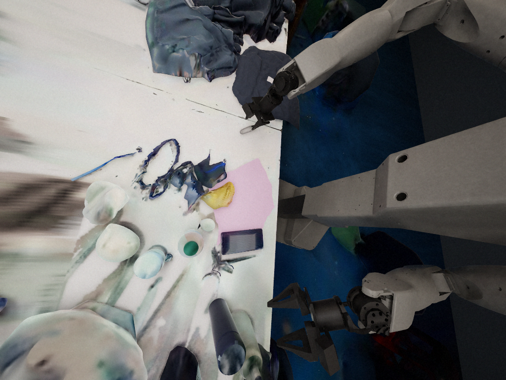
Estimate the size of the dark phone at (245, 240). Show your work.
True size ~ 17.1 cm
Opposite edges: (220, 243), (263, 239)
Size in pixels = sqrt((263 - 220)**2 + (243 - 239)**2) = 43 px
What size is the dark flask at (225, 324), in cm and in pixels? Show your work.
True size ~ 21.2 cm
Opposite edges: (221, 298), (234, 373)
Size in pixels = sqrt((234 - 221)**2 + (373 - 298)**2) = 76 px
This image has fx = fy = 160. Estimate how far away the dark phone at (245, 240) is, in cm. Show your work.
Depth = focal length * true size / size in pixels = 160 * 17.1 / 43 = 63.6 cm
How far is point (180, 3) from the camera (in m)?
0.607
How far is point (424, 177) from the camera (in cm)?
40.1
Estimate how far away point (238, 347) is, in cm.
36.3
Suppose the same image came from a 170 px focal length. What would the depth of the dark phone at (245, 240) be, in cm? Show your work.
Depth = focal length * true size / size in pixels = 170 * 17.1 / 43 = 67.6 cm
